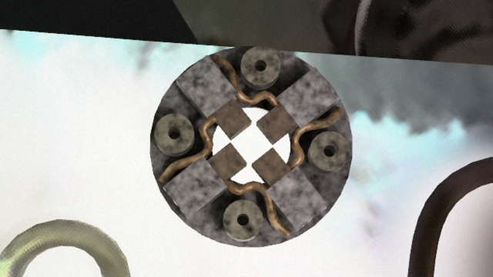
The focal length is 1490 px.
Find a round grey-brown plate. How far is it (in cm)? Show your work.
Pixel: (205, 105)
Edge pixels: (150, 146), (352, 146)
Size in pixels = 352 - 150 = 202 px
Real size: about 6.2 cm
Depth = focal length * real size / size in pixels = 1490 * 6.2 / 202 = 45.7 cm
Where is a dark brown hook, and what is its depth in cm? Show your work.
Pixel: (434, 227)
Edge pixels: (407, 273), (479, 160)
Size in pixels = sqrt((479 - 407)^2 + (273 - 160)^2) = 134 px
Real size: about 4.1 cm
Depth = focal length * real size / size in pixels = 1490 * 4.1 / 134 = 45.6 cm
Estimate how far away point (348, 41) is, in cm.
123.3
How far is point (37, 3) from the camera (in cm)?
129.5
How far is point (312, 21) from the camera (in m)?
1.34
